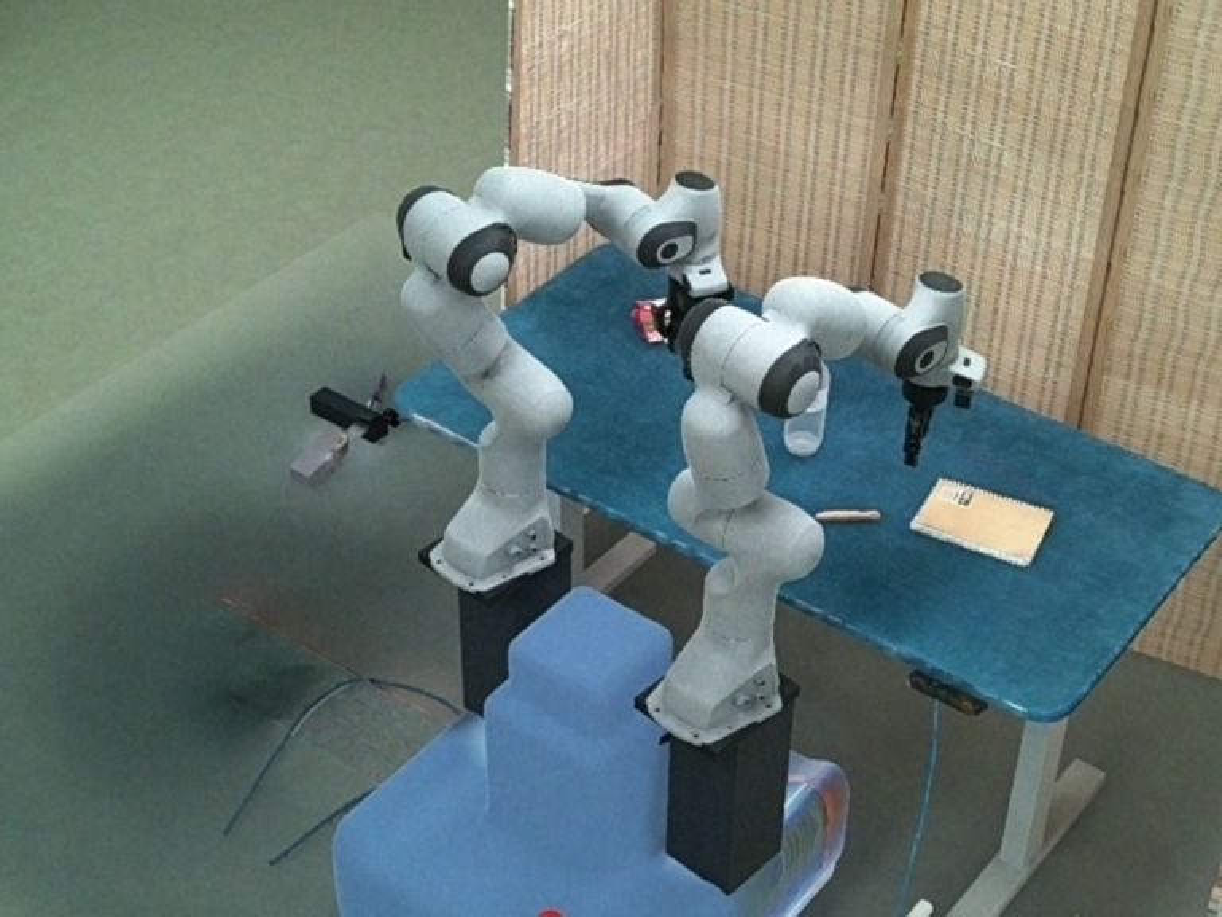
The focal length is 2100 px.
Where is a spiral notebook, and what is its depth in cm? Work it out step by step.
Location: (976, 511)
Endpoints: (924, 502), (1040, 539)
Apparent size = √((1040 − 924)² + (539 − 502)²) = 122 px
Real size ≈ 21.3 cm
Depth = focal length × real size / apparent size = 2100 × 21.3 / 122 = 366.6 cm
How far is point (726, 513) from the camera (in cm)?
308.6
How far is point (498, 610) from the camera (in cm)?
361.3
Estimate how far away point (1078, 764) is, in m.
4.196
